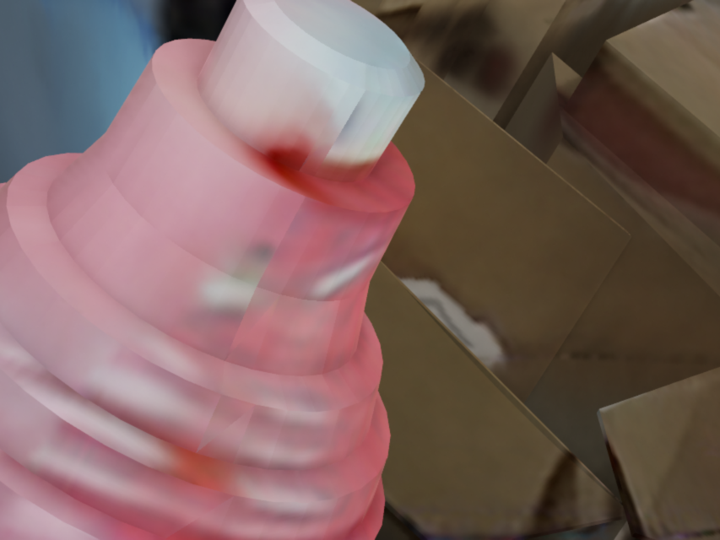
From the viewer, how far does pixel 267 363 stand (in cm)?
59.9

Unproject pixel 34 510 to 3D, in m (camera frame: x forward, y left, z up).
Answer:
(0.580, 0.076, -0.056)

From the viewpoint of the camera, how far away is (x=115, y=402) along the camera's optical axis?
58.5 centimetres

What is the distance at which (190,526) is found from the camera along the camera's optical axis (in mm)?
589

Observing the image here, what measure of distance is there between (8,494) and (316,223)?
0.316 ft

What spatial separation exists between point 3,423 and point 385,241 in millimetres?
103

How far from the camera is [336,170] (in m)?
0.596

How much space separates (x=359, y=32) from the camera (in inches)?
23.70

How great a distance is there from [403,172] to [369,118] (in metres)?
0.038

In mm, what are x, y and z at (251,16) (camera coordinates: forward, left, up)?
(587, 26, 60)

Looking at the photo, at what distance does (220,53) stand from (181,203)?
3.9 centimetres

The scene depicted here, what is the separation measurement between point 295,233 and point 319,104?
0.031 metres

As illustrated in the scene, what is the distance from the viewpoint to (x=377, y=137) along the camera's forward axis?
59.7 cm

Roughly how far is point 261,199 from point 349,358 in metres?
0.062

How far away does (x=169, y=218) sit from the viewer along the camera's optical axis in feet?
1.930

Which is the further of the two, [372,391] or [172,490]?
[372,391]

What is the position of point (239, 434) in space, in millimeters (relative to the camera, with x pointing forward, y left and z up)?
(592, 29, -39)

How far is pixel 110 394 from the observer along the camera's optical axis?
0.585 m

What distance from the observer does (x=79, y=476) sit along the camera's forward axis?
582mm
